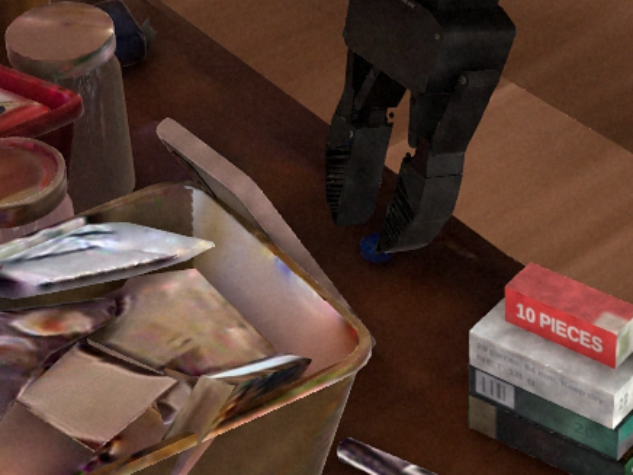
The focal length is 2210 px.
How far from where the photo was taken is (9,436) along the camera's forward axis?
3.507ft

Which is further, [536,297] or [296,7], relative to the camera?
[296,7]

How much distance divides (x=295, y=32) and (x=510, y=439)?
5.763 feet

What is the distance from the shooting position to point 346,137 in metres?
1.257

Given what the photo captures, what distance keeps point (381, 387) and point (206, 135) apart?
0.263 metres

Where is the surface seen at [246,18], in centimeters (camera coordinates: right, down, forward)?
(-9.2, -28.7, 289.0)

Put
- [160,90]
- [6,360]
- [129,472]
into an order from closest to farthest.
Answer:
[129,472] → [6,360] → [160,90]

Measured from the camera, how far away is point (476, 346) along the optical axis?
1119mm

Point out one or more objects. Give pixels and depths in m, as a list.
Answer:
- folded paper [102, 260]: 1.114 m
- menthol cigarette pack [491, 421]: 1.145 m
- beige card [76, 403]: 1.054 m
- white cigarette carton [609, 407]: 1.080 m

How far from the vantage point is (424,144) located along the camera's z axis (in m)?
1.206

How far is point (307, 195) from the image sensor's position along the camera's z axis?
1.328 metres

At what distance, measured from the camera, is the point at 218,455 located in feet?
3.382

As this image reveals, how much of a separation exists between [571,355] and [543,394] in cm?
2.5

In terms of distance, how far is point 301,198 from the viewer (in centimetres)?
132.6

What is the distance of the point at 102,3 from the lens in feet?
4.811

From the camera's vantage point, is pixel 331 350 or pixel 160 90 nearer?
pixel 331 350

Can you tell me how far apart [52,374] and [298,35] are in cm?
180.6

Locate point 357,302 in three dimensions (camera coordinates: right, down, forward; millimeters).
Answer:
(23, 37, 1246)
